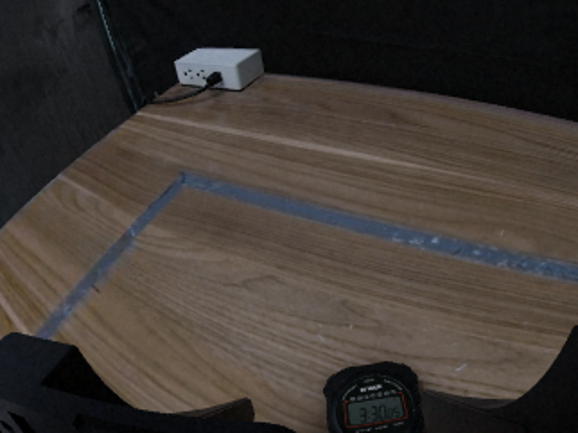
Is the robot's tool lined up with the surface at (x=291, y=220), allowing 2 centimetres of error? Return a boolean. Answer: false
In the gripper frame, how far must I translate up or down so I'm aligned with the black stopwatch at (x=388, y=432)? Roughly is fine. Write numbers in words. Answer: down by six centimetres
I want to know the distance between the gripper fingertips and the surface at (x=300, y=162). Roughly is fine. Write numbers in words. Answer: twenty-nine centimetres
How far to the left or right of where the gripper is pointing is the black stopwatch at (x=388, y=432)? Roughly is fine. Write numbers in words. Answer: right by three centimetres
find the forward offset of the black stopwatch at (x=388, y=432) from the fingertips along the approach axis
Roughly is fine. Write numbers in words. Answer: two centimetres
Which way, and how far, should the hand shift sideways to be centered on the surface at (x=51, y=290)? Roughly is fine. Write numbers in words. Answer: left by twenty-eight centimetres
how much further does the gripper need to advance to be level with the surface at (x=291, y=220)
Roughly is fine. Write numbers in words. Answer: twenty-one centimetres
